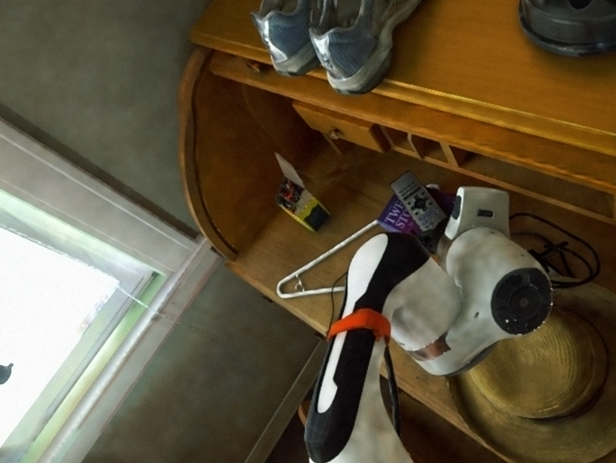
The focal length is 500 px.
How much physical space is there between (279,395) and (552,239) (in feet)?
3.608

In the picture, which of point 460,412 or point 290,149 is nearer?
point 460,412

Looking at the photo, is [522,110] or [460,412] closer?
[522,110]

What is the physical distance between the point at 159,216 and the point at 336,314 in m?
0.434

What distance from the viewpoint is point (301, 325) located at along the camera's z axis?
1.627m

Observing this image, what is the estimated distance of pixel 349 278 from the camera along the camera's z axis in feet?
1.819

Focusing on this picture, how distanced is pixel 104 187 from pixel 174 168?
158 millimetres

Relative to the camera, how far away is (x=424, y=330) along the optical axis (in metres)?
0.532

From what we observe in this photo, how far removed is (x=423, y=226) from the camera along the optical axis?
0.901 m

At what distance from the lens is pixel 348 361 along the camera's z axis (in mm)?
456

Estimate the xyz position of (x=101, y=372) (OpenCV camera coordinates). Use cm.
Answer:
(-44.5, 30.4, 114.7)

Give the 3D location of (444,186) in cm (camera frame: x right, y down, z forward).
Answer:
(28.4, -9.3, 102.4)

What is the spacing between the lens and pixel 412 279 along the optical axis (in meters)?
0.519

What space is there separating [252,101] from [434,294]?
2.234 feet

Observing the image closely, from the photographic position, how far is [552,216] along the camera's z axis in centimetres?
88.8

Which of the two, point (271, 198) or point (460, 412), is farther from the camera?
point (271, 198)

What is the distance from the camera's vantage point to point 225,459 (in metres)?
1.606
